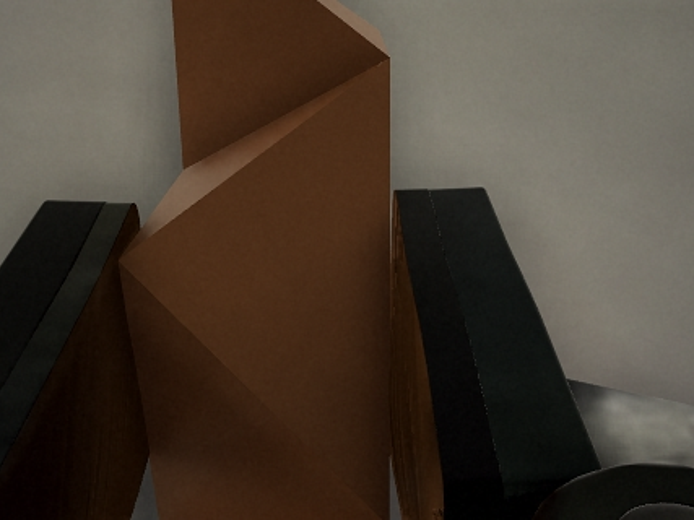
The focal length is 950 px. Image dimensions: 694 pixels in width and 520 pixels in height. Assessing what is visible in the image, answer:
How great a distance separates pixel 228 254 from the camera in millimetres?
68

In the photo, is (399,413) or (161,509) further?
(161,509)

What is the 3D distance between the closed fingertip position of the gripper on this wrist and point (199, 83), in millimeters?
23

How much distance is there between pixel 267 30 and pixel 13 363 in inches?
1.51

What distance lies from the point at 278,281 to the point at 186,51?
3.0 cm

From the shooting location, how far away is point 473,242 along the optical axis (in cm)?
6.4

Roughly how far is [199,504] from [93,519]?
19mm

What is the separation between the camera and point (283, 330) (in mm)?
67

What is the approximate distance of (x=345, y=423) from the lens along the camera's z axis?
6.5cm

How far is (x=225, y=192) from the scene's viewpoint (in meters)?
0.069

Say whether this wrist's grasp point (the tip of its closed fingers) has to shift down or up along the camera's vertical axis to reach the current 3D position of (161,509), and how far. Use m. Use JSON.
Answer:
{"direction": "down", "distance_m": 0.018}

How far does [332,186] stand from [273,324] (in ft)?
0.037

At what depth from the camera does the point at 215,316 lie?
0.067 metres

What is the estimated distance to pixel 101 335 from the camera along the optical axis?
0.063 m

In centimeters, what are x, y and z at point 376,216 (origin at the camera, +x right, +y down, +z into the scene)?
(0.2, -0.3, 6.9)

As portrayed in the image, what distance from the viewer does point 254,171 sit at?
2.75 inches

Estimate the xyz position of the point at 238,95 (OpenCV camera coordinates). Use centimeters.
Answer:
(-1.0, -1.5, 8.6)

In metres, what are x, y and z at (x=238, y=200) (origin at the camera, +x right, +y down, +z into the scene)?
(-0.008, -0.004, 0.069)

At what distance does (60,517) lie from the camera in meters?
0.053

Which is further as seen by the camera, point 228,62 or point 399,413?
point 228,62

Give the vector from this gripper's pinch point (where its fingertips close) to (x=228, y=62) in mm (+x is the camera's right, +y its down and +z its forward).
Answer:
(-4, -21, 4)

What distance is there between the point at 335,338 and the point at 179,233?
0.014m
